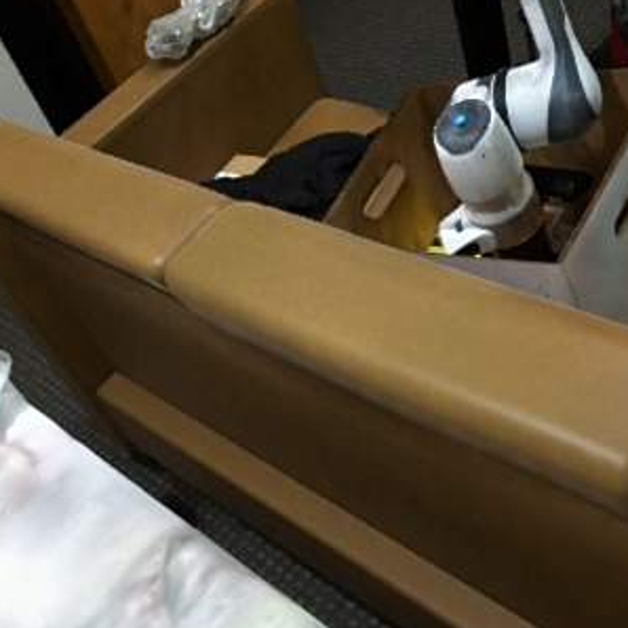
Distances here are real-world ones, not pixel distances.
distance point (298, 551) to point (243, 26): 1.0 meters
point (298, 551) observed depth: 1.5 meters
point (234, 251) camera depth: 1.0 meters
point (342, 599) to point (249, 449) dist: 0.3 meters
